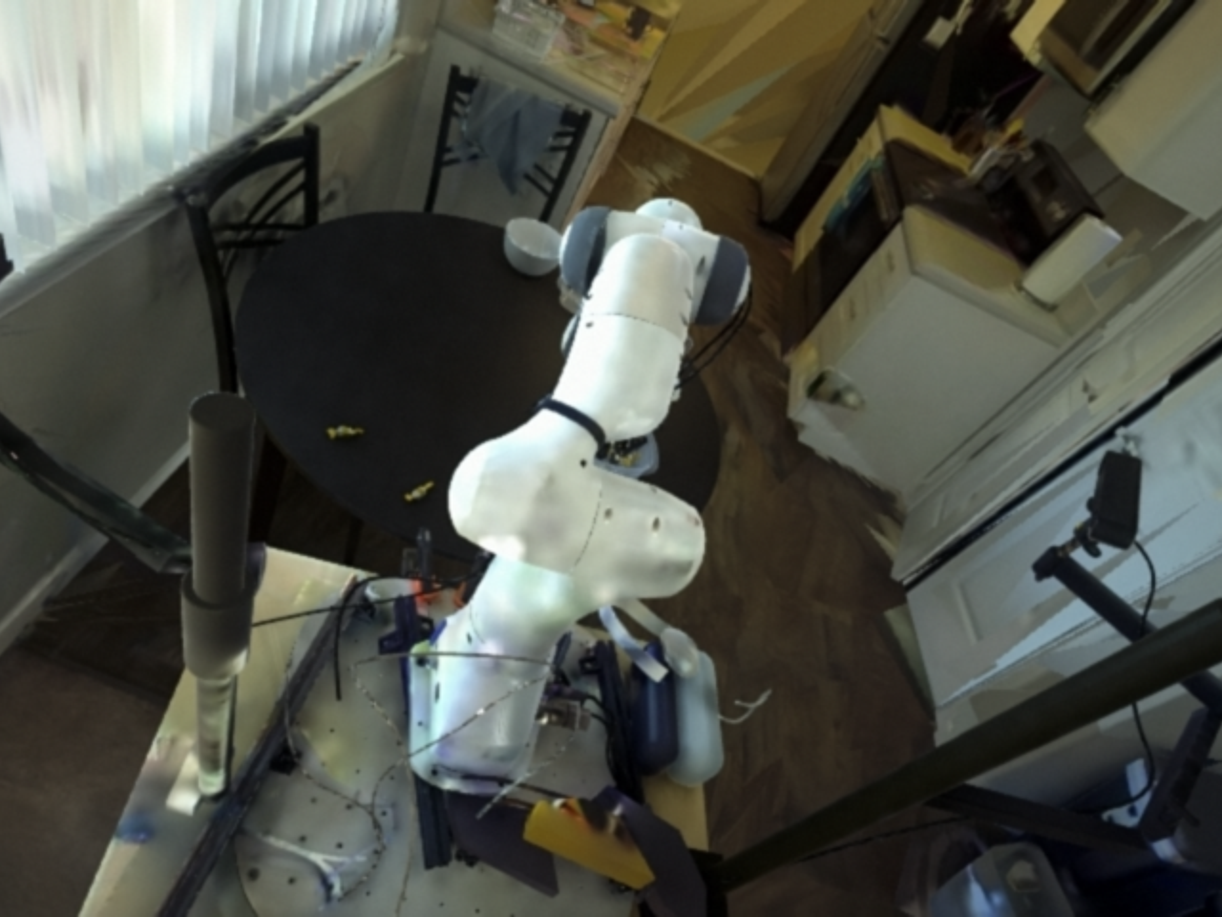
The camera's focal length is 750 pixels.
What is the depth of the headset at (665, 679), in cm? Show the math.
True span ≈ 23.4 cm
Edge pixels: (648, 609), (693, 786)
Span in pixels = √((693 − 648)² + (786 − 609)²) = 183 px
Depth = focal length × true span / span in pixels = 750 × 23.4 / 183 = 95.9 cm
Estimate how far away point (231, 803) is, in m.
0.79
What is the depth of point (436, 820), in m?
0.84
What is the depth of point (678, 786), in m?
1.01
